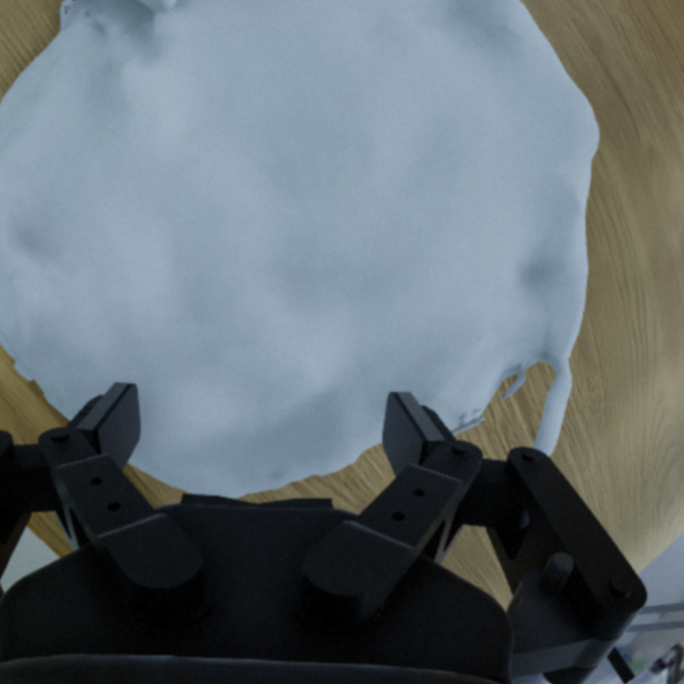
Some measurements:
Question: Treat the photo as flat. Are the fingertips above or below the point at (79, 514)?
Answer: Above

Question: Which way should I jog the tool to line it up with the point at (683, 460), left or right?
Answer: right

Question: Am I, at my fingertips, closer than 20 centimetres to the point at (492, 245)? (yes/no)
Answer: Yes

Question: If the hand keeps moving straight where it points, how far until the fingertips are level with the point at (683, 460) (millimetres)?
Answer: 76

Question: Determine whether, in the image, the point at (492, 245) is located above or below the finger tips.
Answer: Above

